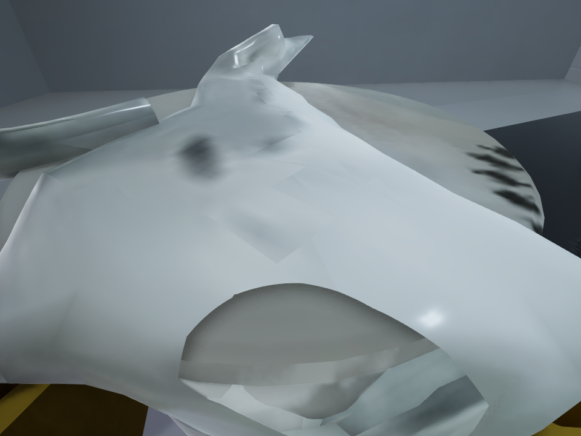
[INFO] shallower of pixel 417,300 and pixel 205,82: Pixel 417,300.
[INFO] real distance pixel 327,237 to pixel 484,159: 3.6 cm.
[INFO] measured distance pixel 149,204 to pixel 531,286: 2.9 cm.
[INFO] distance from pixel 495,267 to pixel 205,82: 7.2 cm.
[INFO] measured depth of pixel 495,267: 2.0 cm.
